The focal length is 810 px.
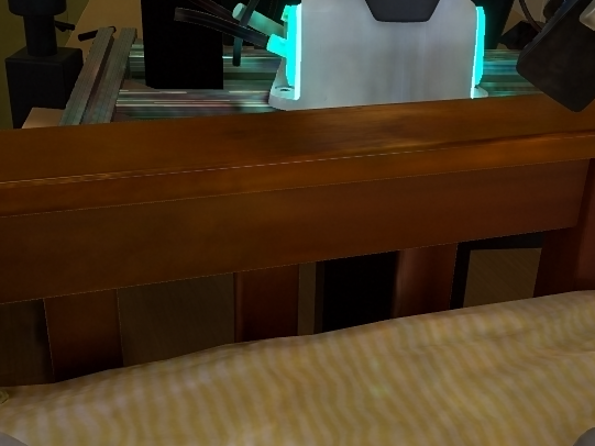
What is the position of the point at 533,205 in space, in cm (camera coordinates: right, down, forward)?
(13.4, -1.0, 45.2)

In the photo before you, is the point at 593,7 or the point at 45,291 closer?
the point at 593,7

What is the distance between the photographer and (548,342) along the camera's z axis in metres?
0.411

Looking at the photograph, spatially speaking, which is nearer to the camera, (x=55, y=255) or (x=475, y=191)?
(x=55, y=255)

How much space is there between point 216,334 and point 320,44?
1.243 metres

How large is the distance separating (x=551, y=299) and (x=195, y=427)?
0.705ft

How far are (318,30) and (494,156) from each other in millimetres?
252

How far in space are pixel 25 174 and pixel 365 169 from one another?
0.495 ft

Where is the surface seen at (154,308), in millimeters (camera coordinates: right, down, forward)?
(-322, 192, 1866)

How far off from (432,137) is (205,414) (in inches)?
6.67

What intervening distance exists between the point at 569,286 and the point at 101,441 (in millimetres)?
288

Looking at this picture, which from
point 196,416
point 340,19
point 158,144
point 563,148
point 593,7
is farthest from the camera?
point 340,19

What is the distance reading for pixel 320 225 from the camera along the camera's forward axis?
0.417 m

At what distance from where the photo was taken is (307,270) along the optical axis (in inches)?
79.81

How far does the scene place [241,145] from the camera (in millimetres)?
380

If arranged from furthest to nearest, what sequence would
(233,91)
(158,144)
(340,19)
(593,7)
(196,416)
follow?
1. (233,91)
2. (340,19)
3. (158,144)
4. (196,416)
5. (593,7)

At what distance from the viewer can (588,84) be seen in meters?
0.203

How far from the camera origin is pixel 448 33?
0.606 metres

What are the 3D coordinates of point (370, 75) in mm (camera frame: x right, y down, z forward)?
(54, -111, 601)

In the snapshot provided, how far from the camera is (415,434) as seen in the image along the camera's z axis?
1.139 ft

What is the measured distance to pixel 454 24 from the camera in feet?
2.001

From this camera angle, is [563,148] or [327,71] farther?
[327,71]

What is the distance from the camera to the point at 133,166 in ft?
1.167
